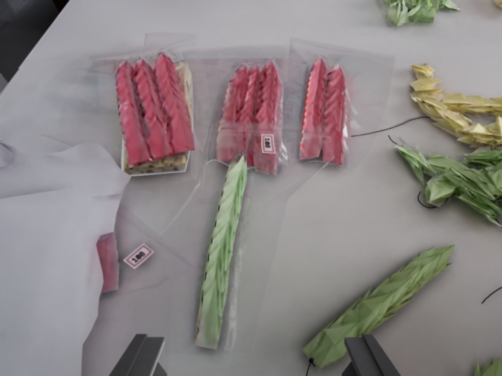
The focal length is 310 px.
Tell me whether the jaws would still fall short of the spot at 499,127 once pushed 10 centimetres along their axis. yes
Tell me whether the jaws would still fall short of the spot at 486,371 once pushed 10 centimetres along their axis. no
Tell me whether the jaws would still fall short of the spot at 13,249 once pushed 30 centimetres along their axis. no
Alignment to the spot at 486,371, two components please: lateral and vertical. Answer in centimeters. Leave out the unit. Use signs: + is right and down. [18.4, 9.4]
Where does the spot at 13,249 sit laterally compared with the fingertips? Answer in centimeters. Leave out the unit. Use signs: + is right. -19.9
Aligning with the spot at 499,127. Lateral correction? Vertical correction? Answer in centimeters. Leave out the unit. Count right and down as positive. [29.9, -9.0]
